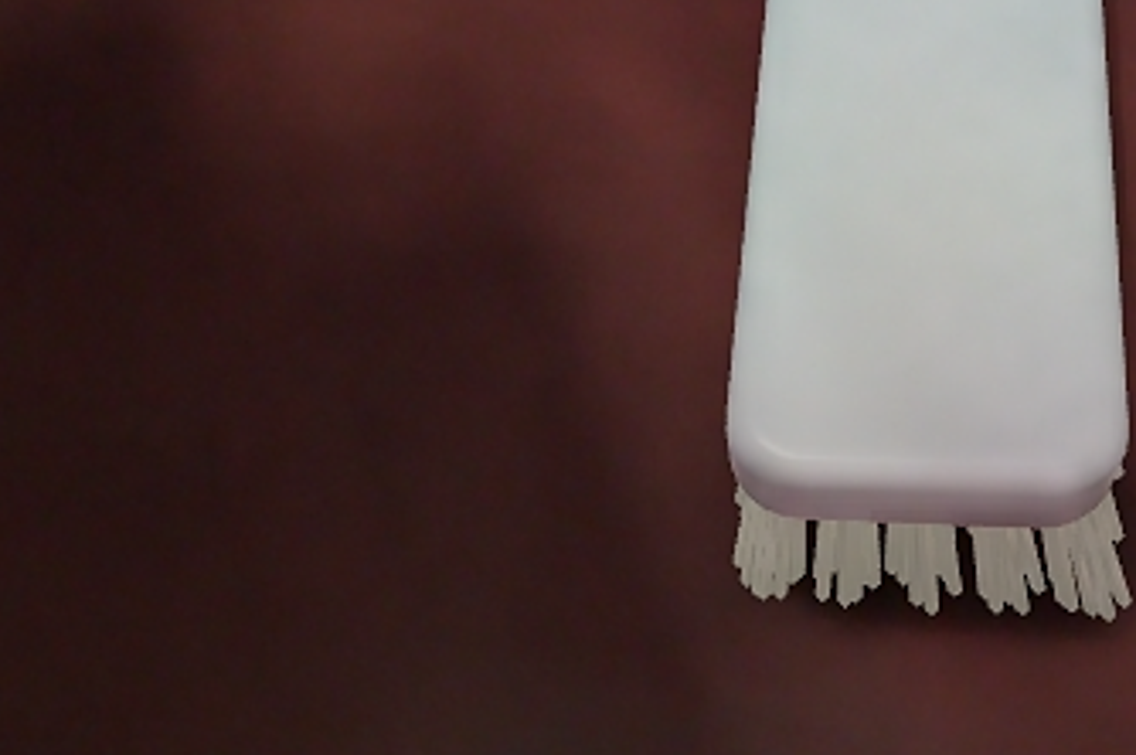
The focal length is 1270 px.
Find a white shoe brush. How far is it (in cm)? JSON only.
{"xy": [977, 8], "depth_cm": 11.6}
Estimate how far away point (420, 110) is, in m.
0.151
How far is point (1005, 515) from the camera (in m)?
0.099
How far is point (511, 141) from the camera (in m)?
0.148
